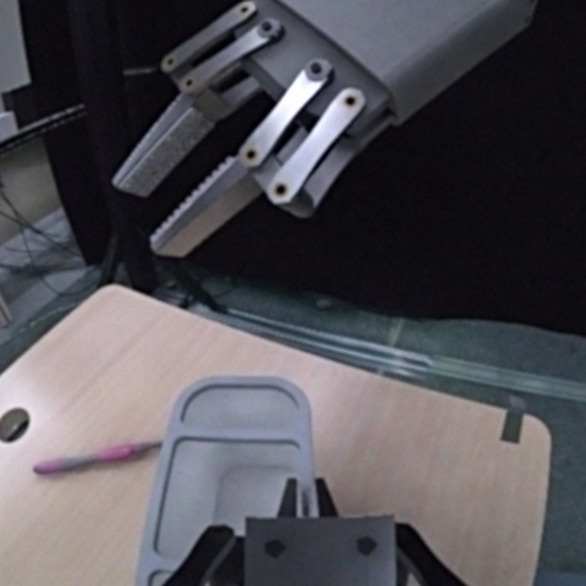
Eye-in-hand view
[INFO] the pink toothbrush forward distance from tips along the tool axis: 6 in.
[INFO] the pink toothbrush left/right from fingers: Left 7 in.
